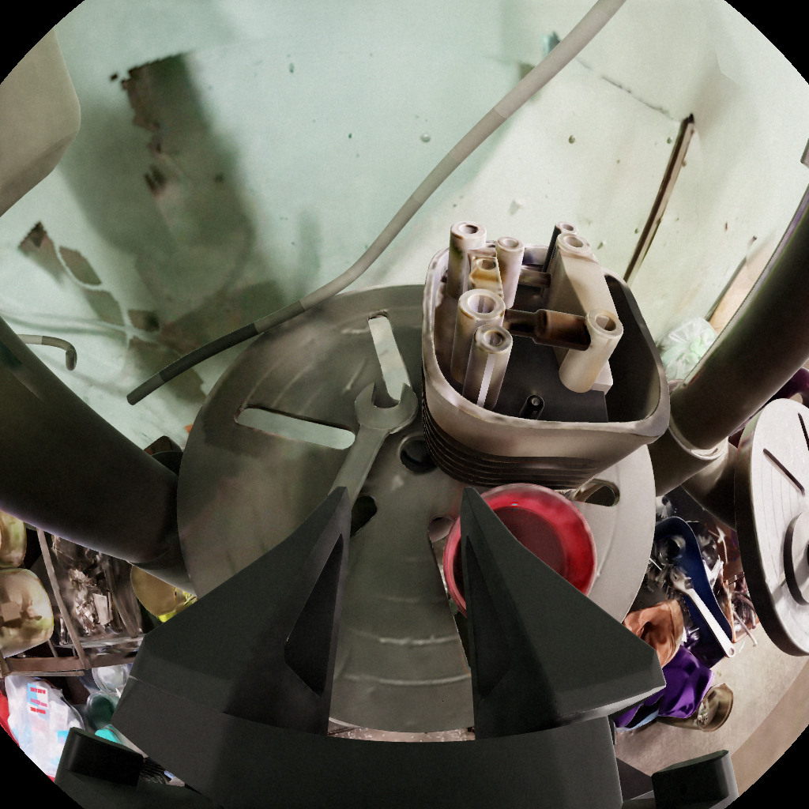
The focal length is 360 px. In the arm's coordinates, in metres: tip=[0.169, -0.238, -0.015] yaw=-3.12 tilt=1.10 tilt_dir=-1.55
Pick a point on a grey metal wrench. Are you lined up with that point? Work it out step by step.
Grey metal wrench: pixel (378, 419)
Going straight down, the gripper lands at: (409, 536)
Offset right in the image ≈ -0.018 m
Offset up in the image ≈ 0.060 m
Image right, in the arm's axes = (cos(yaw), sin(yaw)) = (cos(-3.12), sin(-3.12)) = (-1.000, -0.022)
Image up, in the arm's axes = (-sin(yaw), cos(yaw)) = (0.022, -1.000)
Move = offset right × image right + offset up × image up = -0.018 × (-1.000, -0.022) + 0.060 × (0.022, -1.000) = (0.019, -0.060) m
New position = tip + move = (0.169, -0.238) + (0.019, -0.060) = (0.188, -0.298) m
Distance to move = √(0.019² + (-0.060)²) = 0.063 m
Lined up (within 0.02 m)? 0.063 ≥ 0.02, so no
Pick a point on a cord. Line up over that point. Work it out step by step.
Cord: pixel (570, 44)
Going straight down, the gripper lands at: (409, 536)
Offset right in the image ≈ 0.069 m
Offset up in the image ≈ 0.136 m
Image right, in the arm's axes = (cos(yaw), sin(yaw)) = (cos(-3.12), sin(-3.12)) = (-1.000, -0.022)
Image up, in the arm's axes = (-sin(yaw), cos(yaw)) = (0.022, -1.000)
Move = offset right × image right + offset up × image up = 0.069 × (-1.000, -0.022) + 0.136 × (0.022, -1.000) = (-0.066, -0.138) m
New position = tip + move = (0.169, -0.238) + (-0.066, -0.138) = (0.103, -0.376) m
Distance to move = √((-0.066)² + (-0.138)²) = 0.153 m
Lined up already (within 0.02 m)? 0.153 ≥ 0.02, so no
